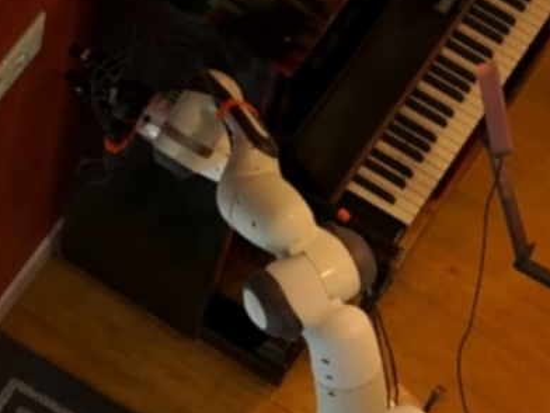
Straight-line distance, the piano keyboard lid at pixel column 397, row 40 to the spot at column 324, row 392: 1.06 m.
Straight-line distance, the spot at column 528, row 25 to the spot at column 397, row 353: 0.87 m.
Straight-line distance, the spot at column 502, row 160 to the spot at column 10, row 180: 1.03 m.
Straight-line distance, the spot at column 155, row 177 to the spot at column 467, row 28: 0.71 m.
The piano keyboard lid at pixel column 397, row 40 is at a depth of 4.44 m.
